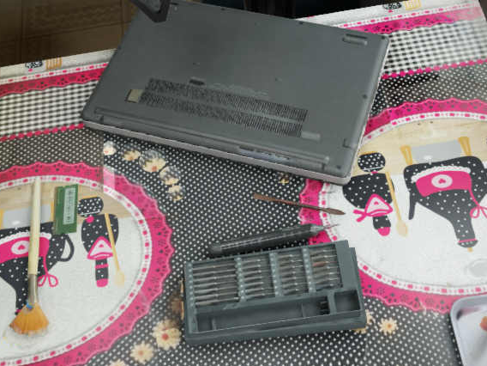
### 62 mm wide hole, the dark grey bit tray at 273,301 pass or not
No

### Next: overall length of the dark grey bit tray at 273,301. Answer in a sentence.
My estimate is 181 mm.

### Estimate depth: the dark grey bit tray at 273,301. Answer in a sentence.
The camera is 666 mm from the dark grey bit tray at 273,301.

